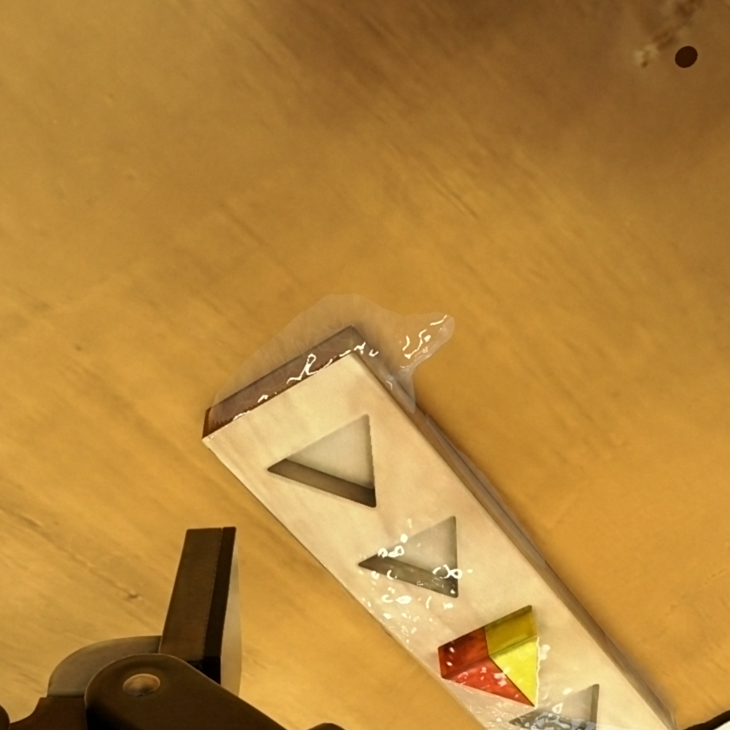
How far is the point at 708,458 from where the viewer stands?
0.345 meters

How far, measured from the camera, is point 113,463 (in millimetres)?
337

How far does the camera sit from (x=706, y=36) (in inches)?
10.53

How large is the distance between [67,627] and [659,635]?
208mm

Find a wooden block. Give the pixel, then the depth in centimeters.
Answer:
(556, 717), 37.4 centimeters

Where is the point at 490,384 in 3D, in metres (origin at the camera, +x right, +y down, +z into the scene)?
(0.037, 0.006, 0.325)

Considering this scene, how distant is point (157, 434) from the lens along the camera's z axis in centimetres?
33.1

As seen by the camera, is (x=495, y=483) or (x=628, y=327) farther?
(x=495, y=483)

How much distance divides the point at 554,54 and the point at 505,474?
0.136m

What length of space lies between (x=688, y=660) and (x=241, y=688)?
163 mm

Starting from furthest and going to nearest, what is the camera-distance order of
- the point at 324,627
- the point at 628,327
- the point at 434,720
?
the point at 434,720
the point at 324,627
the point at 628,327

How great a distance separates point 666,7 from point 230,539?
0.184 m

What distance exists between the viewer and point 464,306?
309 millimetres

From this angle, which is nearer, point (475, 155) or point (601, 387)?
point (475, 155)

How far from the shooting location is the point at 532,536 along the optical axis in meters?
0.361

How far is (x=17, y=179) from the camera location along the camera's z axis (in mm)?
281

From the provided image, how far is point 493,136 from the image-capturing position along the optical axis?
0.280 m

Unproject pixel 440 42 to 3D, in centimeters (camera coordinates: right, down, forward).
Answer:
(1.8, -7.9, 26.5)
